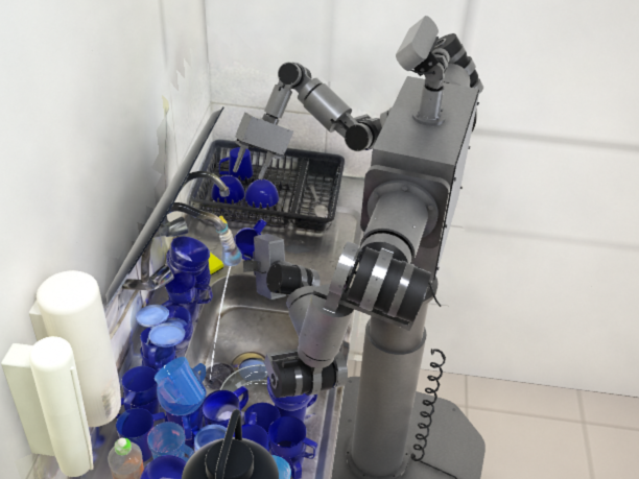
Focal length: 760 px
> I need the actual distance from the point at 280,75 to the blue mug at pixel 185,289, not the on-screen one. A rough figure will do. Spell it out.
sixty-three centimetres
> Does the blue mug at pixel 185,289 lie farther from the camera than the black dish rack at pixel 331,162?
nope
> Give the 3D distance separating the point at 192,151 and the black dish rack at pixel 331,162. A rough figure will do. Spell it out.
eighty-eight centimetres
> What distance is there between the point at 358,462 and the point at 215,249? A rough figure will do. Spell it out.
seventy-six centimetres
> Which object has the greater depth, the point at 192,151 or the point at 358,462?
the point at 358,462
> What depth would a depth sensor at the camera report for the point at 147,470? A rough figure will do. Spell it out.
one hundred fifty-two centimetres
